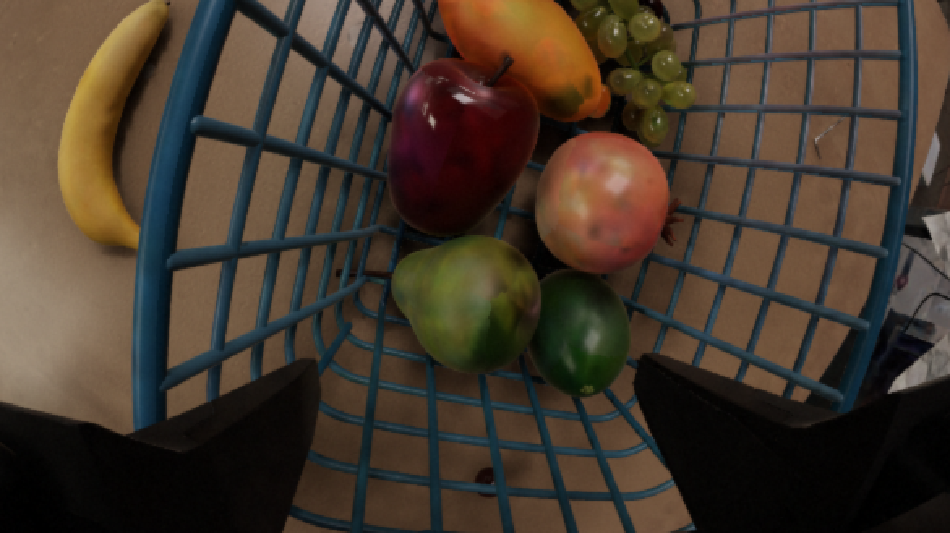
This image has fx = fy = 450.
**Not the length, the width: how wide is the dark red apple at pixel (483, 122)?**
About 6.6 centimeters

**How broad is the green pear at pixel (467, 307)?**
About 6.4 centimeters

